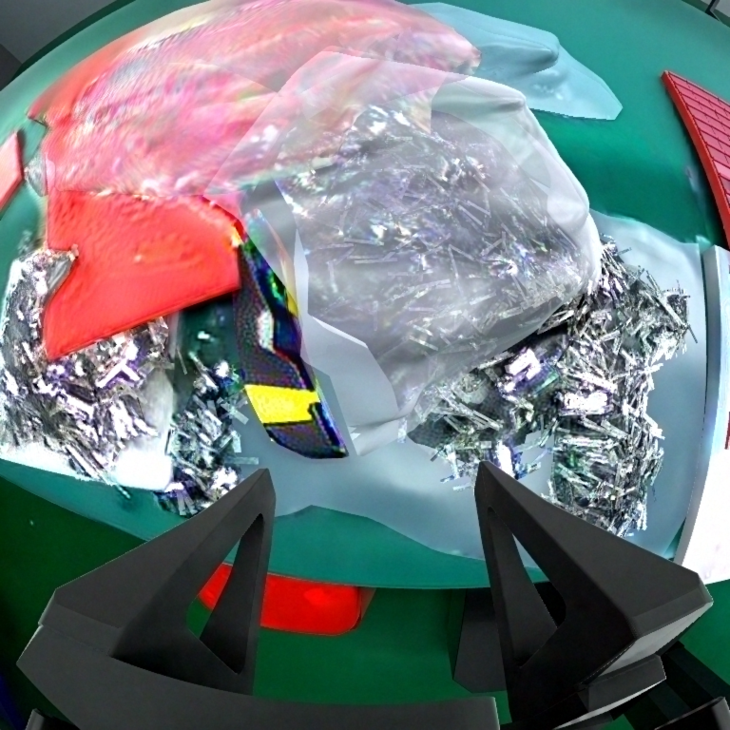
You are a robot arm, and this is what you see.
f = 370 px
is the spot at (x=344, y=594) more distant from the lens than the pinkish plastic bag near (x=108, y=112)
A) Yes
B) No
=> A)
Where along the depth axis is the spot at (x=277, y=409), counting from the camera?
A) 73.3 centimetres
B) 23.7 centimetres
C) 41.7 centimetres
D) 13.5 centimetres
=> B)
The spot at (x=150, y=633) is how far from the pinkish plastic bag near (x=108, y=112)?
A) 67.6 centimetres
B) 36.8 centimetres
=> B)
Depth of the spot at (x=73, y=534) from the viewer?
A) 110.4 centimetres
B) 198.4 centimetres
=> A)
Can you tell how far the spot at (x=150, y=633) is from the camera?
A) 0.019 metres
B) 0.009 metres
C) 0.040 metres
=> C)
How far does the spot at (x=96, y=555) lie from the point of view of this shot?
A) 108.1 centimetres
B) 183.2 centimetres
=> A)
